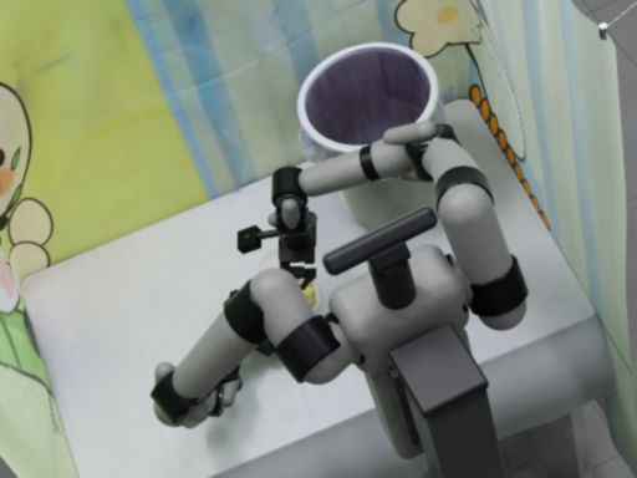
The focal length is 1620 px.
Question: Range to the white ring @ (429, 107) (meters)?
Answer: 2.96

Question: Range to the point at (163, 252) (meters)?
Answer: 3.27

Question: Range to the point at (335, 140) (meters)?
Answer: 3.18

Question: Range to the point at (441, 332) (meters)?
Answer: 2.46

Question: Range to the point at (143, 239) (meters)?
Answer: 3.30

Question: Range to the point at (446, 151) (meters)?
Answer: 2.60

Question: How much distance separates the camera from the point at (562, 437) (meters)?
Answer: 3.68

